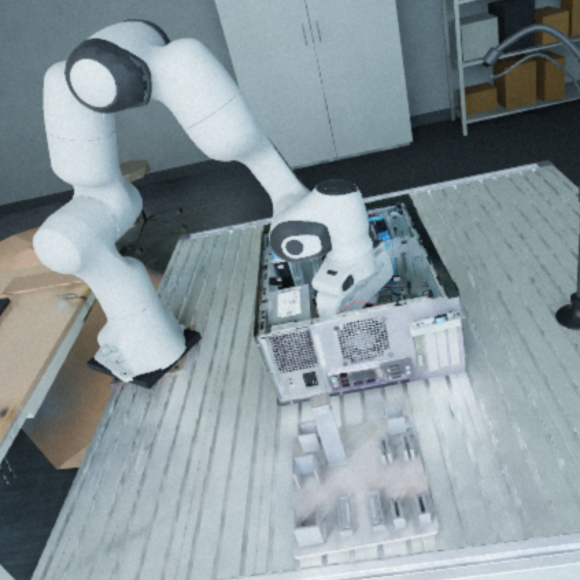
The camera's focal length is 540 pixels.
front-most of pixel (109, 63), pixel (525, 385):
pixel (109, 63)
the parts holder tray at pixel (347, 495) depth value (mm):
814
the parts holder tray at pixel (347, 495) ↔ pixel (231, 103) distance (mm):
620
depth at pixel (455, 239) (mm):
1367
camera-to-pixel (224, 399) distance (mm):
1084
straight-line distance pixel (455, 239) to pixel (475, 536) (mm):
805
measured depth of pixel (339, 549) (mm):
763
